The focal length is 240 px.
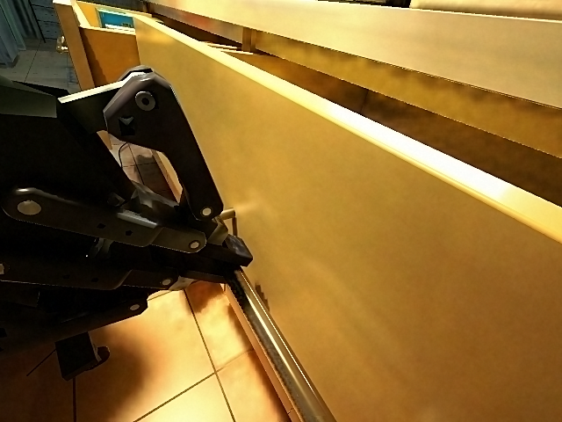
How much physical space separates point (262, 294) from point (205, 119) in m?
0.143

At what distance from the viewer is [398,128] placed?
577 mm

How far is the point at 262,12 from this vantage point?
338mm

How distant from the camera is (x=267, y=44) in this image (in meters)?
0.395

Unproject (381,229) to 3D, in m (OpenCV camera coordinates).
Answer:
(0.033, 0.006, 0.078)

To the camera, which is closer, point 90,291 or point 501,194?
point 501,194

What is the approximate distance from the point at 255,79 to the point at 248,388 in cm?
88.3

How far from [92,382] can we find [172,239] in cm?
91.6

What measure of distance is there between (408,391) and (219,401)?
83.0 centimetres

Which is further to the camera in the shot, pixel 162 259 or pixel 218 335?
pixel 218 335

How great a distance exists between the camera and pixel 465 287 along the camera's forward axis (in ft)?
0.200

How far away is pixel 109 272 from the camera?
0.094 meters

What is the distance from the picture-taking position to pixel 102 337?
786 mm

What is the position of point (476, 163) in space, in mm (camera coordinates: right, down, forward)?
(387, -93, 468)

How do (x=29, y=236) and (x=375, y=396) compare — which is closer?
(x=29, y=236)

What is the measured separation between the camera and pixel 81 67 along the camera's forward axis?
1.101 ft

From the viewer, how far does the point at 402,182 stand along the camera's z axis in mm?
68

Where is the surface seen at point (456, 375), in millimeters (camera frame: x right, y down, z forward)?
(51, 48, 69)

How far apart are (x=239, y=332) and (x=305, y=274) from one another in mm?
866

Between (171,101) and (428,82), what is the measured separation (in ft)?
0.783

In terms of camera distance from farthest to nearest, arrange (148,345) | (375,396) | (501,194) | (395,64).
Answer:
(148,345), (395,64), (375,396), (501,194)

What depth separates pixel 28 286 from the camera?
8.8cm

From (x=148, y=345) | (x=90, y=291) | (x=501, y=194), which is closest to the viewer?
(x=501, y=194)
